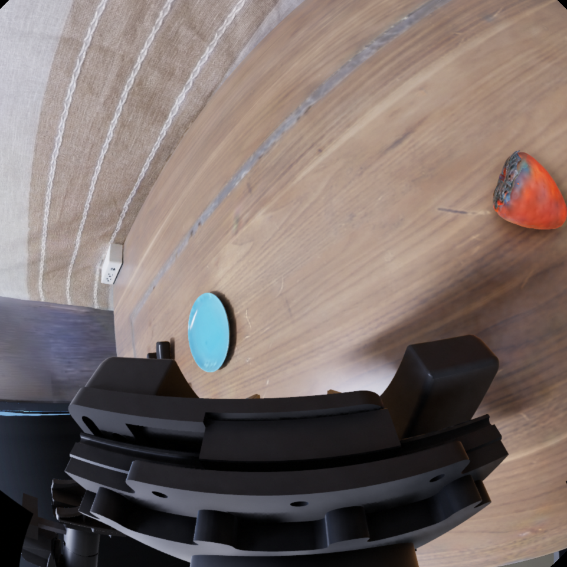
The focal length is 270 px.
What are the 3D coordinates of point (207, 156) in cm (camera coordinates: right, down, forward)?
(-12.5, -20.8, 39.6)

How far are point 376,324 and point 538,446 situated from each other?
0.494ft

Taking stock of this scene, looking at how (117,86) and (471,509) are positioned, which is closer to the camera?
(471,509)

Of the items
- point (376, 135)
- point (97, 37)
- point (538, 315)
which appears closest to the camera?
point (538, 315)

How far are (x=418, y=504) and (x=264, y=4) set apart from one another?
572 mm

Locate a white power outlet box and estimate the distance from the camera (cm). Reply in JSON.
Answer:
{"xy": [111, 262], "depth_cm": 68.4}

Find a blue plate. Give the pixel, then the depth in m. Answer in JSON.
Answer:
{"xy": [214, 340], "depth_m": 0.319}

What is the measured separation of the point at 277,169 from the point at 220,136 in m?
0.17

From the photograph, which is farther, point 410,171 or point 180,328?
point 180,328

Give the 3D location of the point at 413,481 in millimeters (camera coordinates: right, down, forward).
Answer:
(17, 27, 27)

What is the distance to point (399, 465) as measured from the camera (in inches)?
1.08

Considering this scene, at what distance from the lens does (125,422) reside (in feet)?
0.12

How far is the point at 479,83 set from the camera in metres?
0.13

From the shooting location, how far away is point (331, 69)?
0.23m

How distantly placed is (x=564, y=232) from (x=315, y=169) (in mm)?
213

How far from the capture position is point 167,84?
0.37 m

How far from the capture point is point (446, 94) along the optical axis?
0.492ft

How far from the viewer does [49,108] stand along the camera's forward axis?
11.30 inches

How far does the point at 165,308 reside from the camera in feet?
1.45
